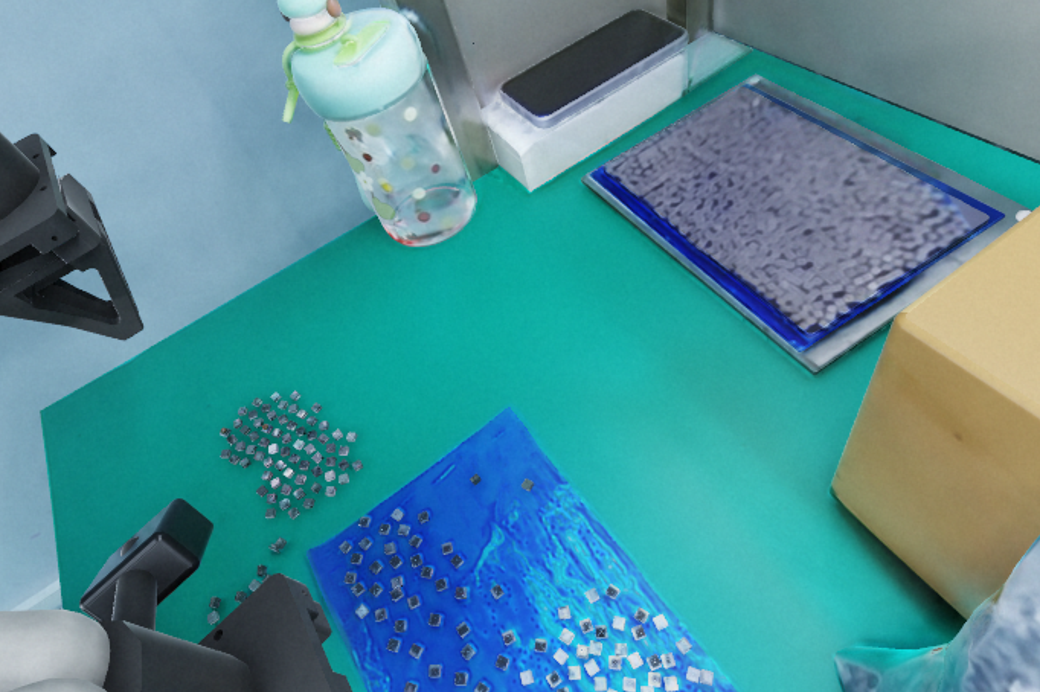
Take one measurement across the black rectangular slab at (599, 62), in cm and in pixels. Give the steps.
Actual size ~ 15.9 cm
Edge pixels: (515, 111), (670, 22)
Apparent size = sqrt((670 - 515)**2 + (111 - 22)**2) = 179 px
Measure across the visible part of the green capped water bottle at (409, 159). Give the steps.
Actual size ~ 8.2 cm
Edge pixels: (361, 185), (454, 135)
Apparent size = sqrt((454 - 361)**2 + (185 - 135)**2) = 106 px
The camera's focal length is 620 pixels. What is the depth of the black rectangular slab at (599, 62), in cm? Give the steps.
Distance from the camera = focal length * actual size / apparent size = 620 * 15.9 / 179 = 55.1 cm
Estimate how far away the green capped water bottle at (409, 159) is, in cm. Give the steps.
Distance from the camera = focal length * actual size / apparent size = 620 * 8.2 / 106 = 48.0 cm
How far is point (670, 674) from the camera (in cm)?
30.0
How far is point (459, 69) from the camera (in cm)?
49.0
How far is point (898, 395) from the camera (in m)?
0.234
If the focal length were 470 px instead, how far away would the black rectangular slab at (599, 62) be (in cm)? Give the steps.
Distance from the camera = focal length * actual size / apparent size = 470 * 15.9 / 179 = 41.7 cm
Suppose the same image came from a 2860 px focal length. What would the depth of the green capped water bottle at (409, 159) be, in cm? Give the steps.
Distance from the camera = focal length * actual size / apparent size = 2860 * 8.2 / 106 = 221.2 cm
